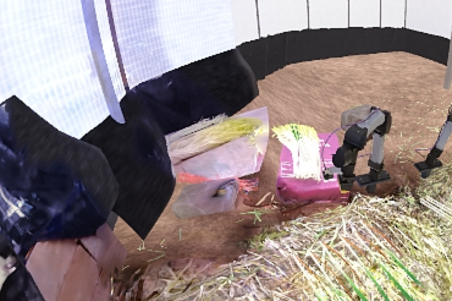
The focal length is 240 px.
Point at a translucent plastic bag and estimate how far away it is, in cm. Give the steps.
Location: (207, 201)
Edges: (173, 203), (239, 192)
Apparent size = sqrt((239 - 173)^2 + (203 - 192)^2) = 67 px
True size ≈ 37.9 cm
Distance = focal length * true size / apparent size = 240 * 37.9 / 67 = 135.8 cm
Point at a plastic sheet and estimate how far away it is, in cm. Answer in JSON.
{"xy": [249, 144], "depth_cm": 185.3}
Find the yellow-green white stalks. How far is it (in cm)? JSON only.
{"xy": [298, 164], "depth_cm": 128.0}
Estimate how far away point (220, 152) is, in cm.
180.0
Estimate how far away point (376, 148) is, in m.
1.108
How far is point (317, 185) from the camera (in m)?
1.217
